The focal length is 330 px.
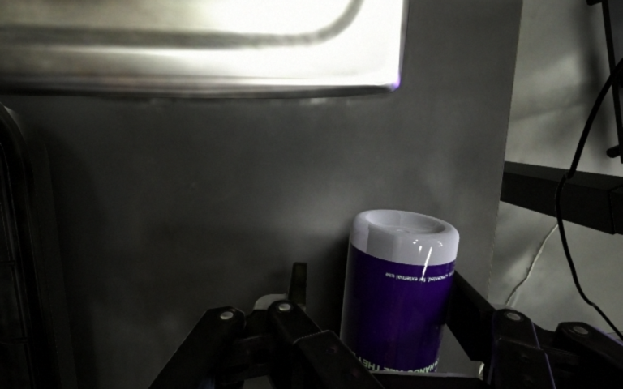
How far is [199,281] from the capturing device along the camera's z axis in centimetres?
16.4

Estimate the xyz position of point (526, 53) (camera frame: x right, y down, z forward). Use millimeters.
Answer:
(700, -459, 1077)

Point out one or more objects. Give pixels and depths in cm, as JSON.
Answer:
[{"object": "black dish rack", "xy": [29, 341], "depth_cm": 11.0}]

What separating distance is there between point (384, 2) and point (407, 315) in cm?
13.6

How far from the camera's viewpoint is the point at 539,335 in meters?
0.112

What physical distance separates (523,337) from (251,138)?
12.8cm

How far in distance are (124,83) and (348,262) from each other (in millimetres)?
124

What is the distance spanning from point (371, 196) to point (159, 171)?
0.337 ft

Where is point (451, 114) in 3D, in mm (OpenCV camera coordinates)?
(71, -41, 167)

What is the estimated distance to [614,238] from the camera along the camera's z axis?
127.7 centimetres

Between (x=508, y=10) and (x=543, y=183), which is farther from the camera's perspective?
(x=543, y=183)

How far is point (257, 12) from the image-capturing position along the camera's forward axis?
0.144m

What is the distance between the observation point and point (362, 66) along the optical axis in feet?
0.498

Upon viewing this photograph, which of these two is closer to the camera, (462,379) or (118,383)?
(462,379)

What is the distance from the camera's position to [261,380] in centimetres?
18.0

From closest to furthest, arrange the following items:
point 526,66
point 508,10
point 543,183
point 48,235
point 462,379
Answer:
point 462,379
point 48,235
point 508,10
point 543,183
point 526,66

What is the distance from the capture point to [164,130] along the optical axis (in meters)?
0.148

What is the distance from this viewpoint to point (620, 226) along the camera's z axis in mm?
433
